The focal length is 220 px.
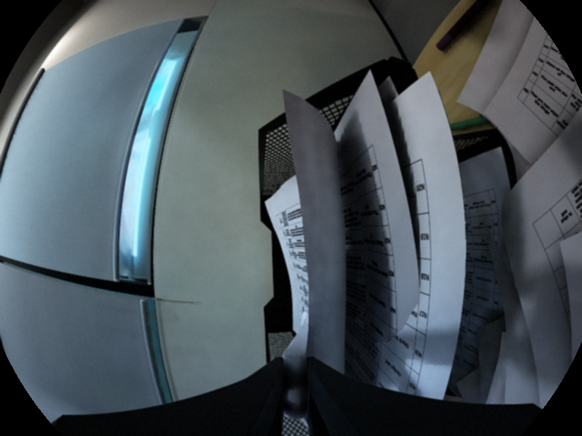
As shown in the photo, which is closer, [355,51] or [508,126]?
[508,126]

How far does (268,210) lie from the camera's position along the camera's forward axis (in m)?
0.33

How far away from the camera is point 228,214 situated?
51.1cm

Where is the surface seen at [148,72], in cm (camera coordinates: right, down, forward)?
(-51.9, -53.0, 54.5)

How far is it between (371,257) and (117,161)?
2.281 ft

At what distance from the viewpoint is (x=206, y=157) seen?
52.8 centimetres

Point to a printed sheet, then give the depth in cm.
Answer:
(326,322), 8.9 cm

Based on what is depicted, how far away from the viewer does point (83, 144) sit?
1.550 feet

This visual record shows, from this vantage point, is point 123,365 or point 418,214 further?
point 123,365

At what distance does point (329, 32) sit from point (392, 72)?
0.98 m

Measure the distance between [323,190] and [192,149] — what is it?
55.0cm

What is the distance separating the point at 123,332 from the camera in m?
0.41

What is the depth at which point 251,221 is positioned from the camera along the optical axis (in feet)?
1.70

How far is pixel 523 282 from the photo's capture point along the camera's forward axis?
7.5 cm

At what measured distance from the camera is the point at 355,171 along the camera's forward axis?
109 mm

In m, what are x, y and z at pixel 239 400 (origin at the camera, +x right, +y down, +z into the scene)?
(-0.009, 0.031, 0.027)

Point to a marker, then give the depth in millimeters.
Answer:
[452, 32], 123 millimeters

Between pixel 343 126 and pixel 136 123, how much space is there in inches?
26.88

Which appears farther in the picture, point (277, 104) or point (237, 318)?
point (277, 104)
